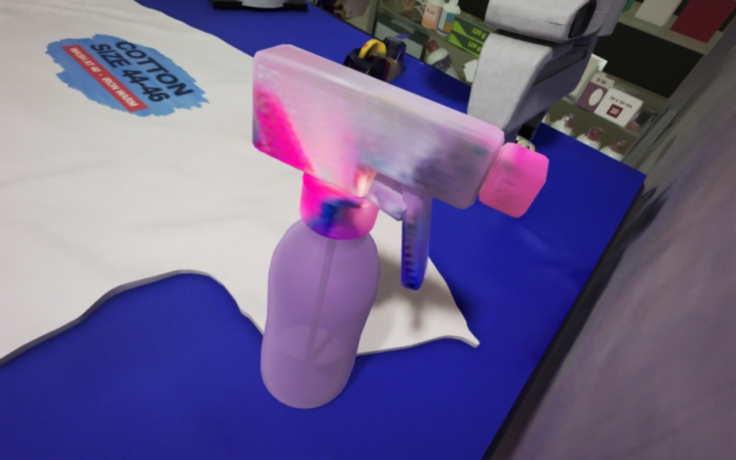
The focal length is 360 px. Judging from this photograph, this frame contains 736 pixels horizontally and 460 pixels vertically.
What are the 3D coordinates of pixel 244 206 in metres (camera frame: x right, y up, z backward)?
(-0.105, 0.020, -0.307)

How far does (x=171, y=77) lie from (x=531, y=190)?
1.540 feet

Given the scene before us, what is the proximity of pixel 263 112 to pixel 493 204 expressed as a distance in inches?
3.08

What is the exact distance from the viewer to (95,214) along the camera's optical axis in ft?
0.911

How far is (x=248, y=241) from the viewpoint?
281 millimetres

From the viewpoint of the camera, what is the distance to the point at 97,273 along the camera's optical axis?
242 millimetres

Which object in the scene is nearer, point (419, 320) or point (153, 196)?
point (419, 320)

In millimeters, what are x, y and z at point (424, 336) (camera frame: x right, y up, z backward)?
(39, -74, -252)

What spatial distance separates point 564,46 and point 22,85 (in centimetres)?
51.4

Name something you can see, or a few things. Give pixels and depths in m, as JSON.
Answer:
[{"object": "purple spray bottle", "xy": [314, 280], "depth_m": 0.139}]

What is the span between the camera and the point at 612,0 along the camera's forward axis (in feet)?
0.893

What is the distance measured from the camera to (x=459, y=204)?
10.6cm

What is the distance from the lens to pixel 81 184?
0.292 metres

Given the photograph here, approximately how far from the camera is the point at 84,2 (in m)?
0.532

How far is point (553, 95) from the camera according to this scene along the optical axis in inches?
14.07

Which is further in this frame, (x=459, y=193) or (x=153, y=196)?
(x=153, y=196)

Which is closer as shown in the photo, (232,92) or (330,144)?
(330,144)

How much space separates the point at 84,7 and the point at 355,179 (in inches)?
25.44
